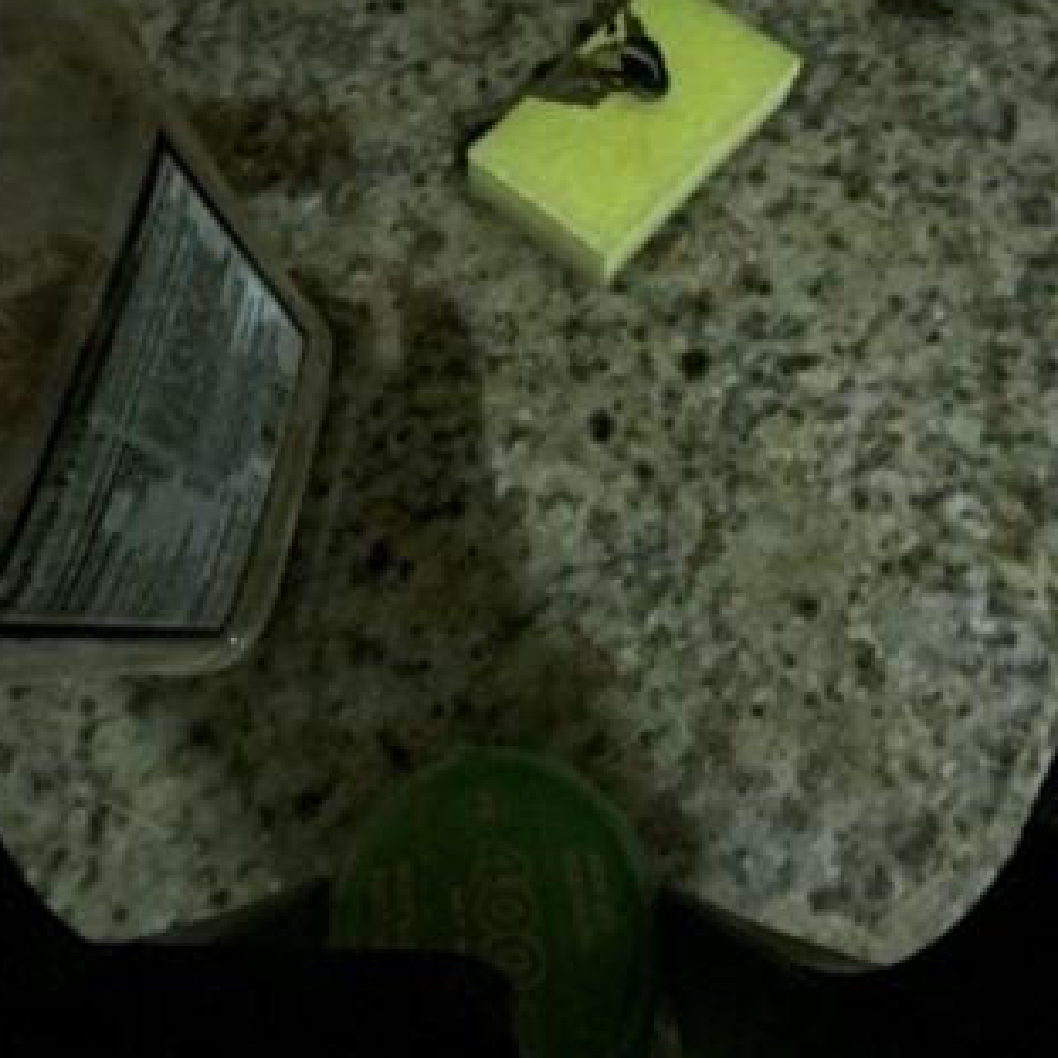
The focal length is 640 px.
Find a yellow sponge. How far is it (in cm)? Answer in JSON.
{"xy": [618, 184], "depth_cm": 22.8}
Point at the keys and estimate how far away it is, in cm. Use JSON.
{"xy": [635, 66], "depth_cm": 23.6}
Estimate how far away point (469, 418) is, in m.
0.22
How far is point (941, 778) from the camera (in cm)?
19.1
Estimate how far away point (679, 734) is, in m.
0.20
